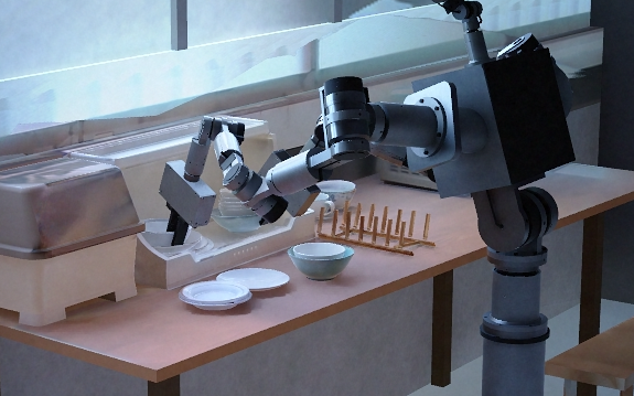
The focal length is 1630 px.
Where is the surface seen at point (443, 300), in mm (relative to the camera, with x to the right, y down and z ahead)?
(395, 319, 5075)

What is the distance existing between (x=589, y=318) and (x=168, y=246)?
1.64m

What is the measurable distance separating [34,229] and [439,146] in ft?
2.71

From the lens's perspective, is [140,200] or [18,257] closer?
[18,257]

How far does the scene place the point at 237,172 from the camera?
3255mm

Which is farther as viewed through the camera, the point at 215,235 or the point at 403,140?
the point at 215,235

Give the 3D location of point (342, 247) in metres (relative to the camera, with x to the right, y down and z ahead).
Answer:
(0.057, 0.112, 3.667)

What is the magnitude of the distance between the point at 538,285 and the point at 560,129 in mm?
326

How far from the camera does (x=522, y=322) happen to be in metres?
3.36

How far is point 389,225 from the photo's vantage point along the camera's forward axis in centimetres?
386.1

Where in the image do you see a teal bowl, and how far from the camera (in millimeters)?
[322,271], 3597 millimeters

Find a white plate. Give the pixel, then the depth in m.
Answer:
[232,293], 3.467 m

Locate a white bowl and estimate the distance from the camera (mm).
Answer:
[310,248], 3697 mm

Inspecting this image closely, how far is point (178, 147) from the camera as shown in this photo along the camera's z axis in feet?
12.31

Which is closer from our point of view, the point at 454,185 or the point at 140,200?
the point at 454,185

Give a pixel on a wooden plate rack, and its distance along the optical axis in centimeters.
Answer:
[360, 243], 391.3 centimeters

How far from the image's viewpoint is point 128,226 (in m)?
3.44

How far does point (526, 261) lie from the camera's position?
130.55 inches

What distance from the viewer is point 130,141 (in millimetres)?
3795

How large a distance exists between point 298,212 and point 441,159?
76.3 cm

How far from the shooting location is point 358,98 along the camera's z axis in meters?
3.04
